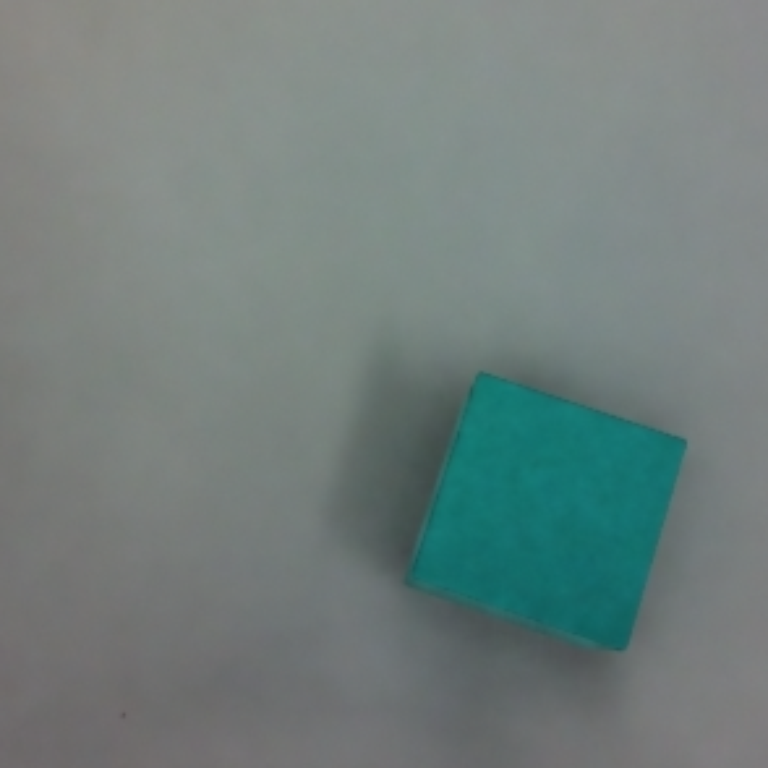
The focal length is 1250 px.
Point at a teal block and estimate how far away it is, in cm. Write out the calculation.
Position in the image: (552, 549)
Opposite edges: (436, 478), (655, 550)
Size in the image = √((655 - 436)² + (550 - 478)²) = 231 px
Physical size ≈ 4.1 cm
Distance from the camera = focal length × physical size / size in the image = 1250 × 4.1 / 231 = 22.2 cm
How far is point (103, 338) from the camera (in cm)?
27.6
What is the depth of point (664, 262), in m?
0.28
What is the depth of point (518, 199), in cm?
27.9
